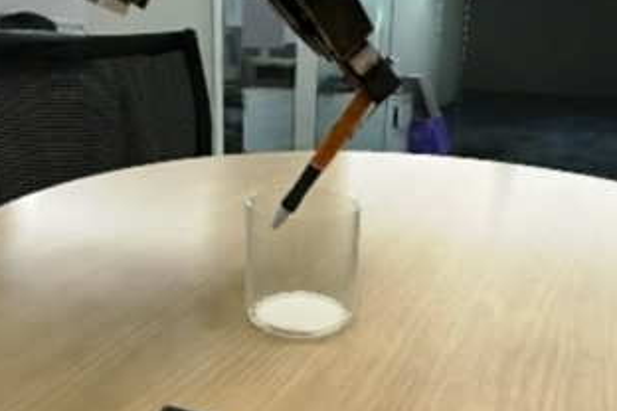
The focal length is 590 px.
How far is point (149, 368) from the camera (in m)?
0.367
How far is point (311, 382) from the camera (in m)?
0.355
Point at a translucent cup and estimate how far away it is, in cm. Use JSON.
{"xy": [317, 244], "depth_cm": 38.1}
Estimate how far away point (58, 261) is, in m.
0.536
